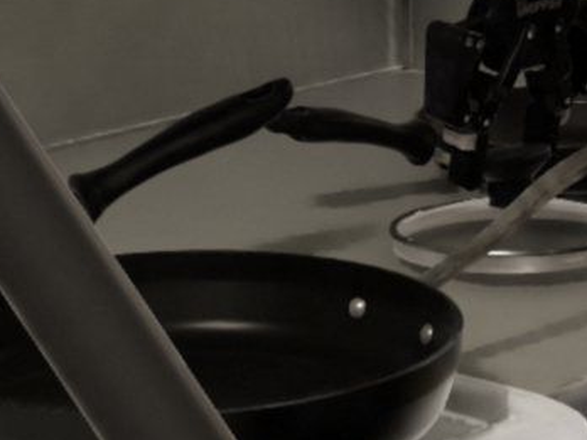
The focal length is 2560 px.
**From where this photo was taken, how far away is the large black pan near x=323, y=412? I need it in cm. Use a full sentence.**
The depth of the large black pan near x=323, y=412 is 109.5 centimeters.

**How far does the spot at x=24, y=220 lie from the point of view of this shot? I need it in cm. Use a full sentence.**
Along the camera's viewing axis, the spot at x=24, y=220 is 57.1 centimeters out.

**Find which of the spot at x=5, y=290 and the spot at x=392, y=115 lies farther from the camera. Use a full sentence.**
Between the spot at x=5, y=290 and the spot at x=392, y=115, the more distant from the lens is the spot at x=392, y=115.

